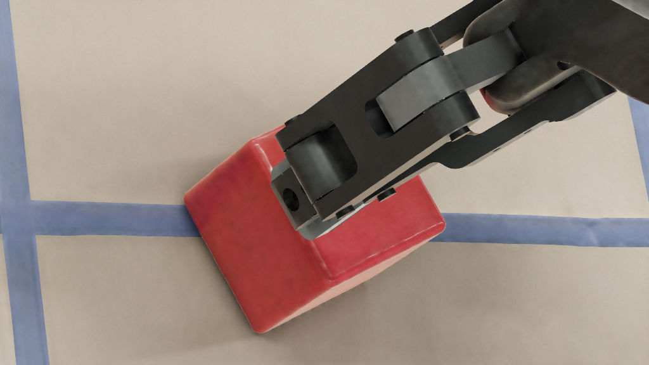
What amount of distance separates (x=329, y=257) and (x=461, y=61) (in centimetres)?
14.7

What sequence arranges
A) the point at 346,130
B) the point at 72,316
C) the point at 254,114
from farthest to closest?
the point at 254,114, the point at 72,316, the point at 346,130

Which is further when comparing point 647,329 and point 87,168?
point 647,329

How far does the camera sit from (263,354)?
711mm

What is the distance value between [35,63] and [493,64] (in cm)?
20.8

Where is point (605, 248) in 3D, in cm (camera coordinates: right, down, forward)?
(9.5, 2.2, 78.9)

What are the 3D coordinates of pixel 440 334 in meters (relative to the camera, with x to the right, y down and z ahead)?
(0.037, 0.048, 0.745)

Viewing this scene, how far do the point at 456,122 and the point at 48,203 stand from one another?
199mm

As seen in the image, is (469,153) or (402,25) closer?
(469,153)

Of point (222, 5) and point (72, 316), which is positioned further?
point (222, 5)

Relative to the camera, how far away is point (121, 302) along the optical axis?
27.35 inches

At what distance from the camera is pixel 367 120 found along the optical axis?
0.547 meters

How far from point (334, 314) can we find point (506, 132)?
17.1cm

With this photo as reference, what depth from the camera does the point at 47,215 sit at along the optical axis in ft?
2.274

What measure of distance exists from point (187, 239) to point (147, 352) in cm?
4.0

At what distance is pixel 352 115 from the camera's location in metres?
0.550

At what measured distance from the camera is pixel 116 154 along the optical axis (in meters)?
0.712

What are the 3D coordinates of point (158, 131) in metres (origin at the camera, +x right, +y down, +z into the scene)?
(-0.051, -0.016, 0.722)

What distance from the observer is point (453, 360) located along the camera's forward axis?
74.4cm

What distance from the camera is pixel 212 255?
712mm

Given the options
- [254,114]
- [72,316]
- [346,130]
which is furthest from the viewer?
[254,114]

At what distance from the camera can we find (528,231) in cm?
77.6

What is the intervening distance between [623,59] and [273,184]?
0.121m
